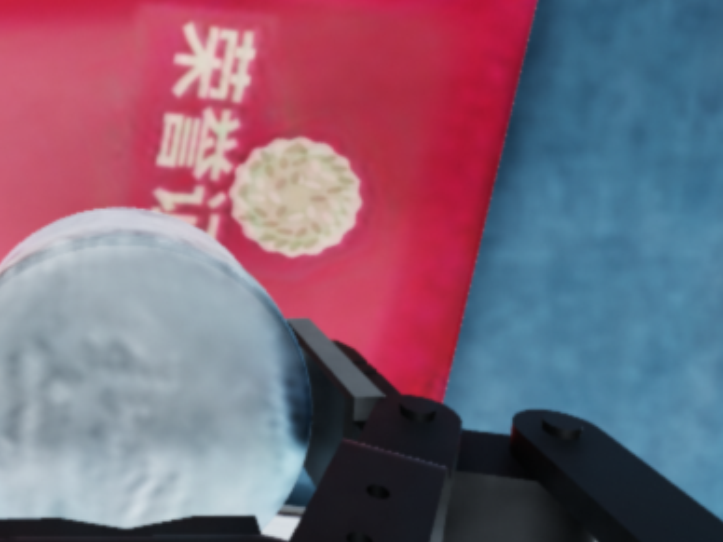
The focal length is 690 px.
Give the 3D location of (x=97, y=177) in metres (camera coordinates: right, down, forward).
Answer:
(-0.076, -0.026, 0.185)

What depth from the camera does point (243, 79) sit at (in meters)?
0.192

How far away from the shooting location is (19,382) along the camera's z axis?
0.111 m

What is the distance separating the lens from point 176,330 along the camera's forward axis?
11.8 centimetres

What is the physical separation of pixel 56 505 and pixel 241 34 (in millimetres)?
130

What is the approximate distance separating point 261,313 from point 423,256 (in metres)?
0.111

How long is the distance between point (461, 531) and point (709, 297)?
0.623 ft

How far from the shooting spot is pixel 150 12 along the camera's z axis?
177mm

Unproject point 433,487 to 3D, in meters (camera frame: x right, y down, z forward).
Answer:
(0.005, 0.023, 0.088)

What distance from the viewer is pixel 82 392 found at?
0.378ft

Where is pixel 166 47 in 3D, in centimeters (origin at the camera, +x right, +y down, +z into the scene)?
(-5.4, -6.2, 18.2)

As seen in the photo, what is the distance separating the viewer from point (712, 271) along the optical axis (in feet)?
0.903

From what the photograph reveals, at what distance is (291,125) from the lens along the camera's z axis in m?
0.201

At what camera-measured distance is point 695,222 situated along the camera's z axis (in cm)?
26.8

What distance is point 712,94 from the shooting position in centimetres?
25.6
